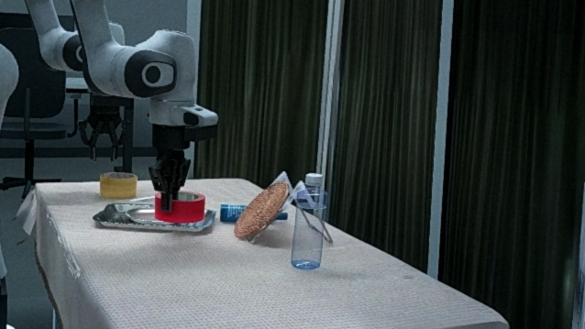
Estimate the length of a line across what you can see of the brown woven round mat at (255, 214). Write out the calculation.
Real span ≈ 15.5 cm
Edges: (235, 235), (287, 183)
Span in the image = sqrt((287 - 235)^2 + (235 - 183)^2) = 74 px
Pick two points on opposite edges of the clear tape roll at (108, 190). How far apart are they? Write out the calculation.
Real span ≈ 9.0 cm
Edges: (100, 186), (136, 186)
Span in the image = 136 - 100 = 36 px
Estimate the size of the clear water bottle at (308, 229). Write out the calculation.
Real span ≈ 15.1 cm
Edges: (305, 270), (313, 187)
Span in the image = sqrt((313 - 305)^2 + (270 - 187)^2) = 83 px
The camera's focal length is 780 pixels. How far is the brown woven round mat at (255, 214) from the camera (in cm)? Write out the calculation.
Distance from the camera = focal length * real span / span in the image = 780 * 15.5 / 74 = 163.4 cm
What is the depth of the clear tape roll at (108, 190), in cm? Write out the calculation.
Distance from the camera = focal length * real span / span in the image = 780 * 9.0 / 36 = 195.0 cm
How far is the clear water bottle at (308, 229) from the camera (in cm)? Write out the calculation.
Distance from the camera = focal length * real span / span in the image = 780 * 15.1 / 83 = 141.9 cm
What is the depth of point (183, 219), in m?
1.54
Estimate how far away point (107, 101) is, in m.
1.88
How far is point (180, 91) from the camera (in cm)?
148.8
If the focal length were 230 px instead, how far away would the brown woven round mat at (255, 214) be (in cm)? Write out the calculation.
Distance from the camera = focal length * real span / span in the image = 230 * 15.5 / 74 = 48.2 cm
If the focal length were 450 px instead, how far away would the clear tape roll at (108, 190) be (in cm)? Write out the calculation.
Distance from the camera = focal length * real span / span in the image = 450 * 9.0 / 36 = 112.5 cm
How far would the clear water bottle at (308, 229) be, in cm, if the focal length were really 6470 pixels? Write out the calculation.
Distance from the camera = focal length * real span / span in the image = 6470 * 15.1 / 83 = 1177.1 cm
